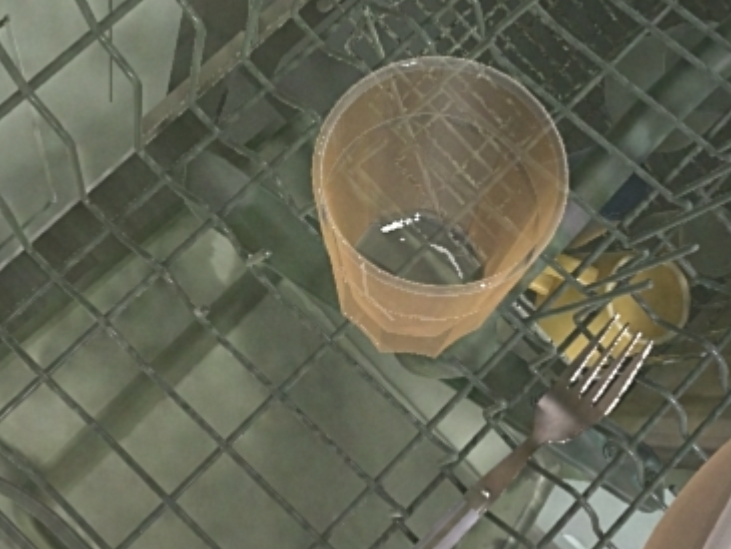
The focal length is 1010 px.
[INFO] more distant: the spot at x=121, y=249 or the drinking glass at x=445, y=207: The spot at x=121, y=249
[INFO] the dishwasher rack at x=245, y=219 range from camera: 48.0 centimeters
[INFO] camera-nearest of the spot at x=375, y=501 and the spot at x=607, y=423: The spot at x=607, y=423
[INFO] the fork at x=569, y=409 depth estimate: 47.9 centimeters
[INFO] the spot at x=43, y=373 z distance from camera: 41.4 centimeters
